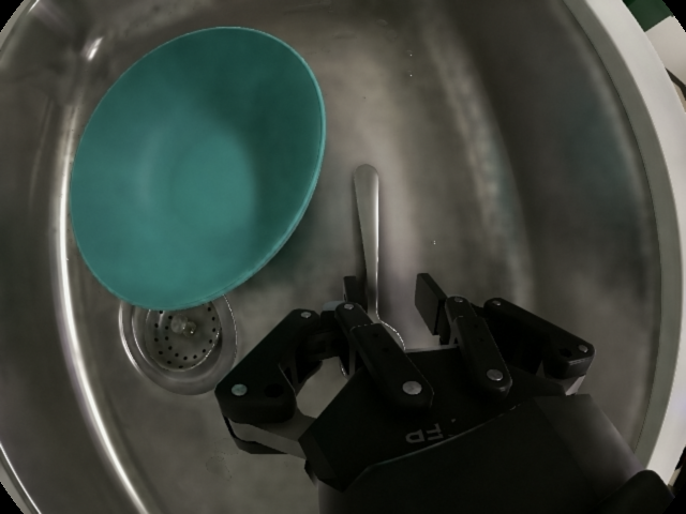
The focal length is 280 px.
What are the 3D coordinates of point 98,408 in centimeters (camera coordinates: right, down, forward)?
(-23.5, 14.6, 17.1)

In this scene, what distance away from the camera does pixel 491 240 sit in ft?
0.642

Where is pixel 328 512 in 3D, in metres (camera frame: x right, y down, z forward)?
(-0.003, 0.050, 0.040)

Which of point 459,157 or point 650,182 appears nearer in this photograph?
point 650,182

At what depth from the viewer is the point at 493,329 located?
0.116 meters

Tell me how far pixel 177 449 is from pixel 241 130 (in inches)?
10.91

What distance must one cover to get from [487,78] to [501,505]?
0.242 meters

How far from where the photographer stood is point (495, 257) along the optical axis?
19.5 cm

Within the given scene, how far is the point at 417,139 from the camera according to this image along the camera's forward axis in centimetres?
19.9

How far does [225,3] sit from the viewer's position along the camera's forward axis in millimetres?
198

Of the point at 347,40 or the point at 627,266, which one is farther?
the point at 347,40

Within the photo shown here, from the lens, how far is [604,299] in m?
0.108

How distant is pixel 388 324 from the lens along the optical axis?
0.186 metres

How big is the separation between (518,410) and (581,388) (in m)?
0.162

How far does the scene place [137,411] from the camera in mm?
181

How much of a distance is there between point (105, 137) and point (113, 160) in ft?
0.061

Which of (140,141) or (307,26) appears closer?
(140,141)
